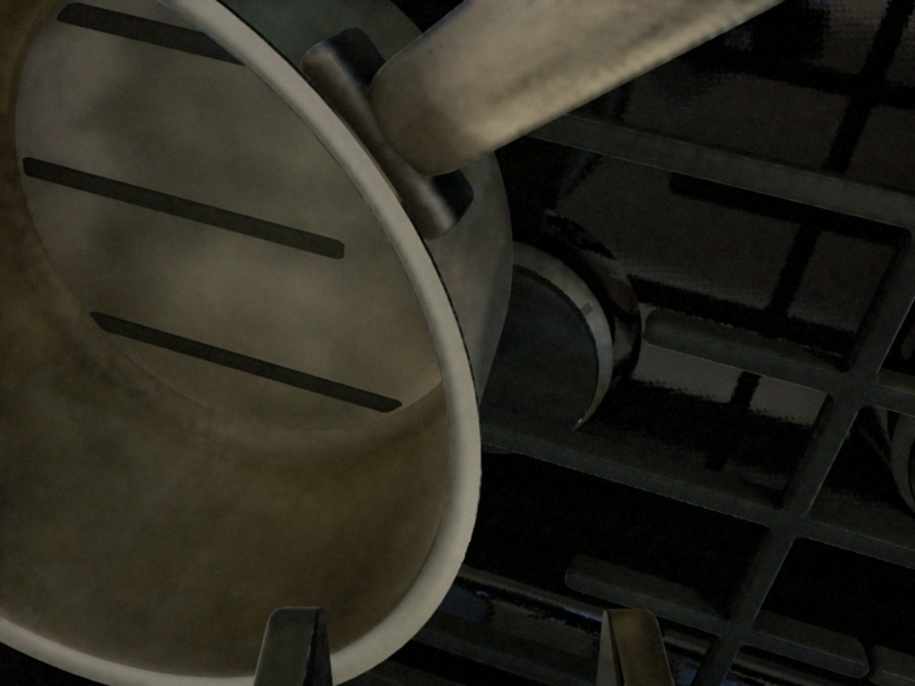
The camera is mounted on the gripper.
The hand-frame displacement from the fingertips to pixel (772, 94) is 9.6 cm to the right, 3.2 cm up and 18.4 cm forward.
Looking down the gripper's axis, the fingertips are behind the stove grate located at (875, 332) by 11.2 cm.
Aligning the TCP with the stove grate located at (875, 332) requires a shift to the right.
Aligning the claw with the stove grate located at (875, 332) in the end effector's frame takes 10.8 cm to the right and 1.1 cm down.
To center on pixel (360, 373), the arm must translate left.
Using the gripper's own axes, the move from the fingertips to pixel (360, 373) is 3.2 cm to the left, 4.8 cm down and 15.0 cm forward.
